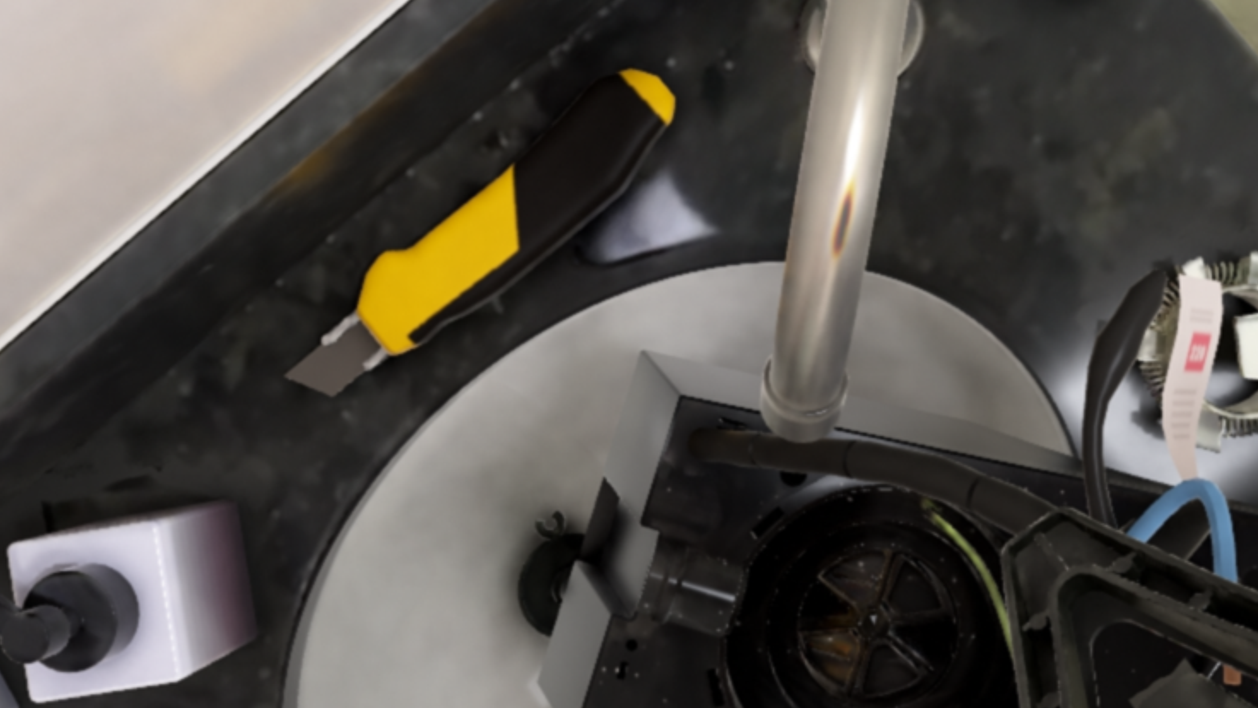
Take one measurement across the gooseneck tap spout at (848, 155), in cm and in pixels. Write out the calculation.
Physical size ≈ 1.7 cm
Endpoints: (803, 148), (883, 161)
Apparent size = sqrt((883 - 803)^2 + (161 - 148)^2) = 81 px
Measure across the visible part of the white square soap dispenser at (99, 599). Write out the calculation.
Physical size ≈ 5.8 cm
Endpoints: (87, 523), (115, 690)
Apparent size = sqrt((115 - 87)^2 + (690 - 523)^2) = 169 px
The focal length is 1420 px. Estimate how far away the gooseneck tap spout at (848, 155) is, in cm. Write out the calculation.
Depth = focal length * physical size / apparent size = 1420 * 1.7 / 81 = 29.8 cm
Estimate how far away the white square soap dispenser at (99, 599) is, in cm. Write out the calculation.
Depth = focal length * physical size / apparent size = 1420 * 5.8 / 169 = 48.7 cm
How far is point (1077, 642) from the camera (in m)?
0.215
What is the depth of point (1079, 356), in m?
0.516
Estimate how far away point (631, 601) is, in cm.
47.7
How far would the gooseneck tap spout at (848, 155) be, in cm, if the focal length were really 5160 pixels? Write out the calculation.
Depth = focal length * physical size / apparent size = 5160 * 1.7 / 81 = 108.3 cm
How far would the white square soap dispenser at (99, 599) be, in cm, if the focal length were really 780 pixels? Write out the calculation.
Depth = focal length * physical size / apparent size = 780 * 5.8 / 169 = 26.8 cm
